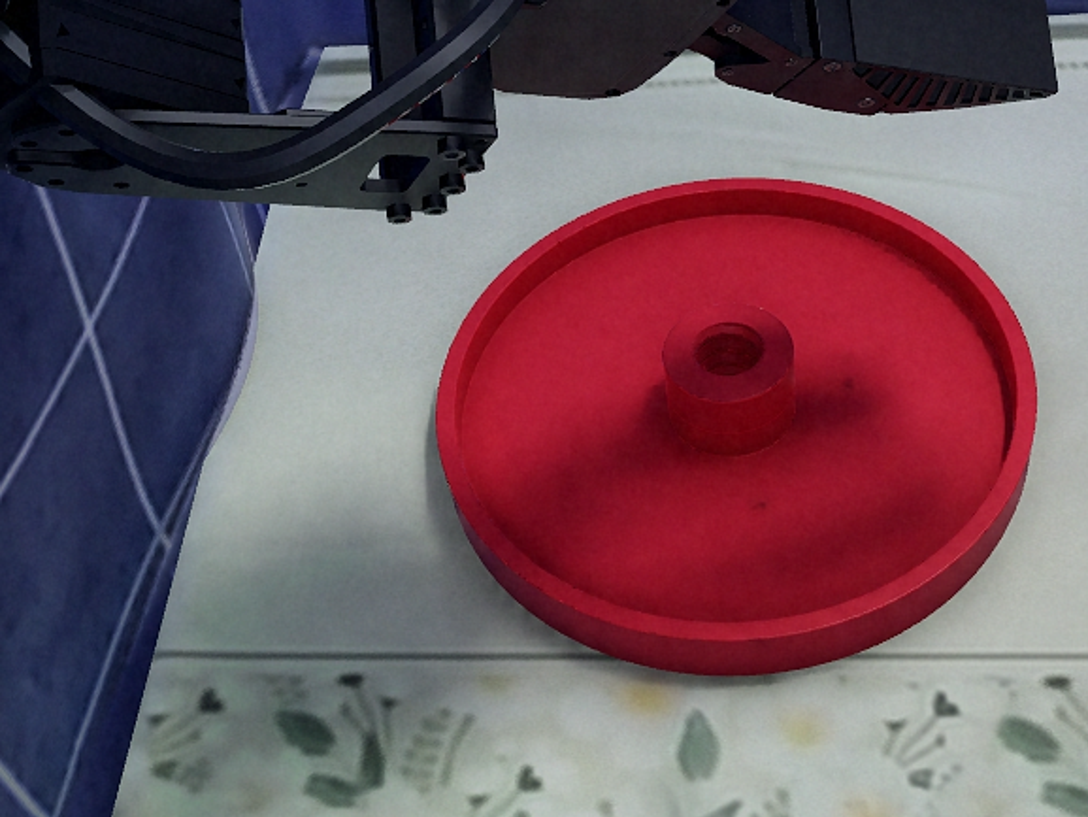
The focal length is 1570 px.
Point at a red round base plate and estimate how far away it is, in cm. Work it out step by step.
Location: (868, 421)
Opposite edges: (436, 426), (1035, 426)
Size in the image = 1035 - 436 = 599 px
Real size ≈ 19.3 cm
Depth = focal length · real size / size in the image = 1570 · 19.3 / 599 = 50.6 cm
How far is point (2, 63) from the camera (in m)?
0.266
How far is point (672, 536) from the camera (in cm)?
50.0
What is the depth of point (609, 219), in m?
0.575
